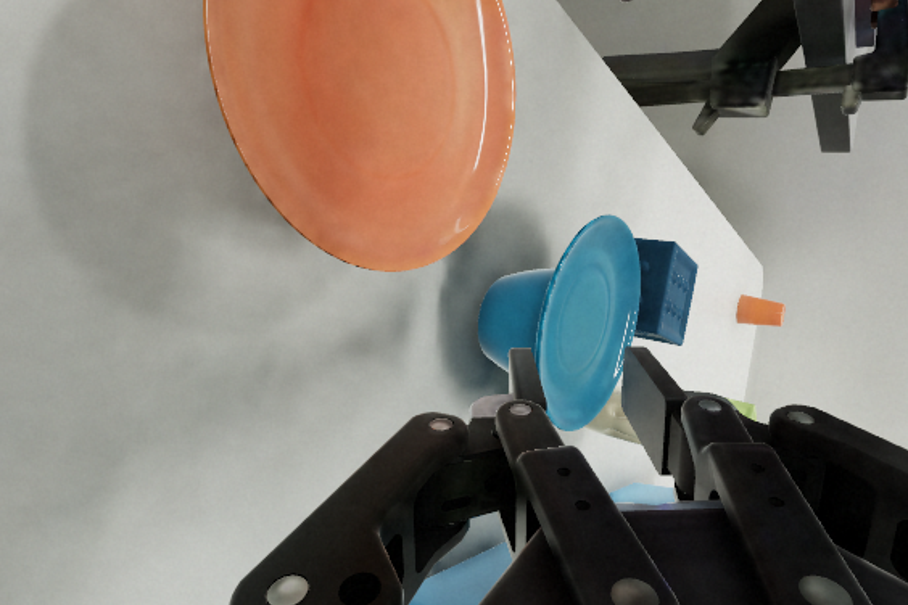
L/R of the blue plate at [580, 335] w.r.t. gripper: right
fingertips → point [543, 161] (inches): 5.8
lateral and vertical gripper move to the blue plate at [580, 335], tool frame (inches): 0.7 right, then 0.7 down
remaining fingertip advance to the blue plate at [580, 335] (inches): 2.9
